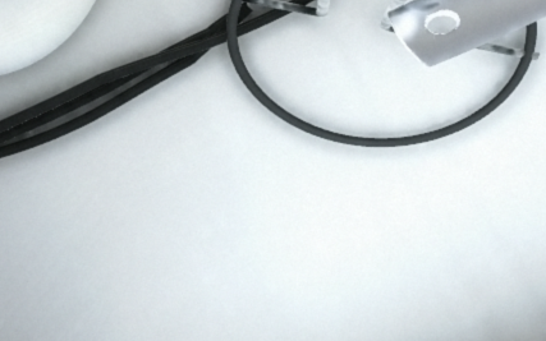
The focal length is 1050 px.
Depth estimate for the spot at <37, 180>, please.
A) 143 millimeters
B) 275 millimeters
C) 74 millimeters
D) 532 millimeters
D)
Say the depth of the spot at <515, 340>.
A) 302 millimeters
B) 509 millimeters
B)
Is the spot at <124, 77> less than 700 millimeters away from where the picture was taken?
A) No
B) Yes
B)
Could you estimate how far the spot at <385, 178> is from the camera?
A) 4162 millimeters
B) 1039 millimeters
C) 2080 millimeters
D) 519 millimeters
D)
Please tell me the depth of the spot at <283, 220> as seen from the camera.
A) 345 millimeters
B) 522 millimeters
B)
From the viewpoint of this shot, is the spot at <293, 72> under 1000 millimeters away?
A) No
B) Yes
B)
